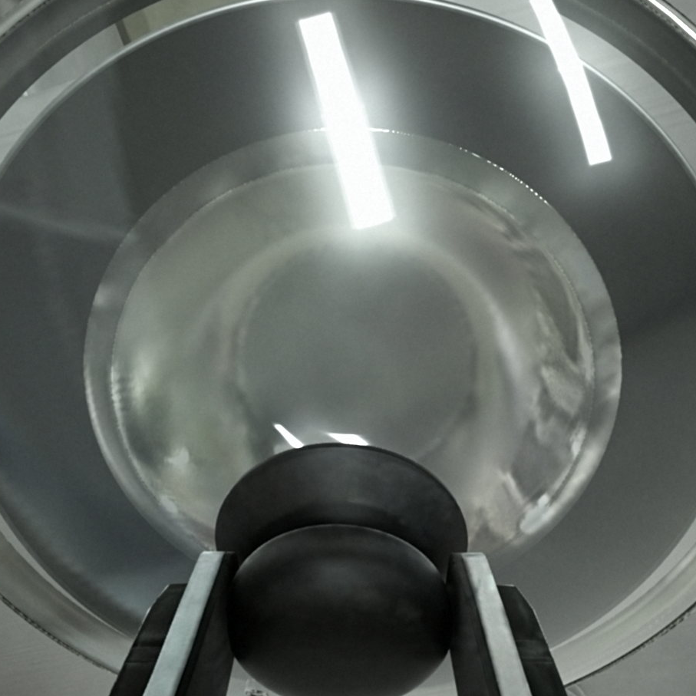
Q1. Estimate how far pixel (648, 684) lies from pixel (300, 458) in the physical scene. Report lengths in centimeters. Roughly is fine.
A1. 42cm

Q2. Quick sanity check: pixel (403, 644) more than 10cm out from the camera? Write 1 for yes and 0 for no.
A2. 0

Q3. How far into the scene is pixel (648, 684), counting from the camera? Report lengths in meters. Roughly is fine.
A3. 0.34m

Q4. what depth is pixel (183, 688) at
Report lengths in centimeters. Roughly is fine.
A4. 7cm

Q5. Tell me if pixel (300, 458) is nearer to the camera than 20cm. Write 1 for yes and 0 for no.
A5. 1

